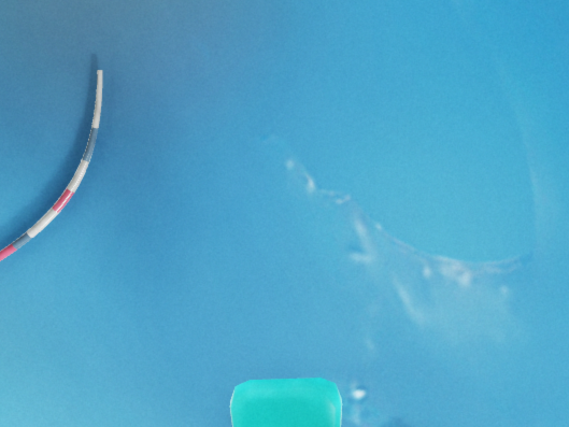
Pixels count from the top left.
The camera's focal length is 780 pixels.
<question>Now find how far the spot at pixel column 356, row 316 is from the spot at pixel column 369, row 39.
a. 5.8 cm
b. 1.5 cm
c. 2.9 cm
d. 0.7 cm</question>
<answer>a</answer>
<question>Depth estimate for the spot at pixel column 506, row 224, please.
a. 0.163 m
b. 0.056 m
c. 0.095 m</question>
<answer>a</answer>
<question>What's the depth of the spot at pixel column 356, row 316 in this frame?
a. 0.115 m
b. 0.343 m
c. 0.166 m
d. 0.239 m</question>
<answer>c</answer>
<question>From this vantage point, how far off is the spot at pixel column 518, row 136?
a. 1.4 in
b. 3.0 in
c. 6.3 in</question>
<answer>c</answer>
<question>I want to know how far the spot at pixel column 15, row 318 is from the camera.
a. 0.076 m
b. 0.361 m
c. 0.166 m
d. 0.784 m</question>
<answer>c</answer>
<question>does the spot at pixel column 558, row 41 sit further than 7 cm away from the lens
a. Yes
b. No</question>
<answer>a</answer>
